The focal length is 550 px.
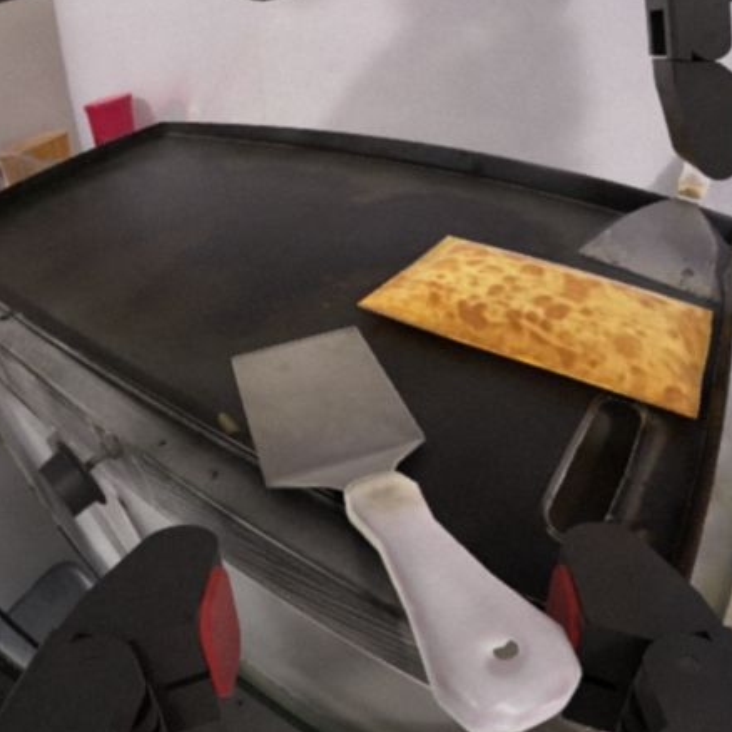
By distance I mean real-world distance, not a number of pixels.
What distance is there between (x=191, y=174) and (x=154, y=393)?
16.30 inches

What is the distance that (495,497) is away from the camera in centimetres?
22.8

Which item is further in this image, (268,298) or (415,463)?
(268,298)

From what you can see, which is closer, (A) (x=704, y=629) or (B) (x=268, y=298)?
(A) (x=704, y=629)

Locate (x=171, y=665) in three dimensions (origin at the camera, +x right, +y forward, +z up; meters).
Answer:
(-0.050, 0.118, -0.074)

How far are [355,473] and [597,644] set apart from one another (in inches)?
5.21

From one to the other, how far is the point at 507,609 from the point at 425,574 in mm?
28

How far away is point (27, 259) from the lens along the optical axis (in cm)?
47.2

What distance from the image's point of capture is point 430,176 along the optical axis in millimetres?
553

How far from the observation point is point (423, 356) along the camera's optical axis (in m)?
0.309

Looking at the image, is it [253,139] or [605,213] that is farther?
[253,139]

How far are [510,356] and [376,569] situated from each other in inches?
5.48

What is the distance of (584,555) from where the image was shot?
138mm

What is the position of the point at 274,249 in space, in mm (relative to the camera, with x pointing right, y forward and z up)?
(-73, 429, 92)

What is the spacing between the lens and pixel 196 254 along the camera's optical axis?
43.4cm

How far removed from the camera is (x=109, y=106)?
889 mm

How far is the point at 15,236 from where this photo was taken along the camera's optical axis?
20.91 inches
